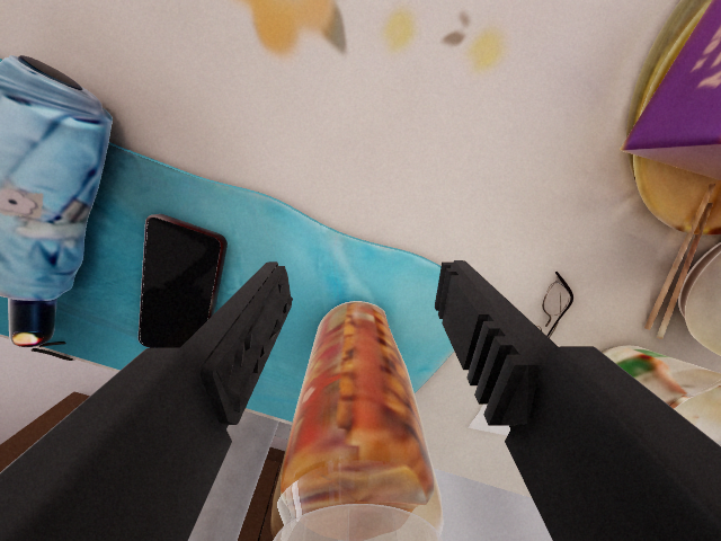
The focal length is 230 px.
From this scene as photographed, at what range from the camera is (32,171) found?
0.588 feet

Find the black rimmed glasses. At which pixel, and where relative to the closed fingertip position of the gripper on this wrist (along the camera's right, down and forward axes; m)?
(555, 306), offset (0.239, 0.039, 0.212)

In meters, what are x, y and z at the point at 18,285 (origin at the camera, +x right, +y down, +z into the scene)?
(-0.318, 0.014, 0.213)

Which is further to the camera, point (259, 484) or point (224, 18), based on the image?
point (259, 484)

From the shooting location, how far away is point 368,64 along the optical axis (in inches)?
8.02

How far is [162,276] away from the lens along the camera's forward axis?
0.830ft

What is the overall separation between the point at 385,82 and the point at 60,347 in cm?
49.7

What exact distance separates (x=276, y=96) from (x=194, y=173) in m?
0.111

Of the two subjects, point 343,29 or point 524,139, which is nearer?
point 343,29

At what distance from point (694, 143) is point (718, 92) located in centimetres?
3.2

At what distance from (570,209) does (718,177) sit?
108mm

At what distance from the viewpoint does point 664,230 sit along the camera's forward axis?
259 mm

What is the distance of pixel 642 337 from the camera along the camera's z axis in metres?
0.308

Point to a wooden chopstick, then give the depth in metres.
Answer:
[696,241], 0.246 metres

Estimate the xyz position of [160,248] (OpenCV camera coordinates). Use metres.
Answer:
(-0.211, -0.023, 0.242)

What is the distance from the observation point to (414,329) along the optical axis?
0.963ft

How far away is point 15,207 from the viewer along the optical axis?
0.615 feet

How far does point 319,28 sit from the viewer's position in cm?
19.5
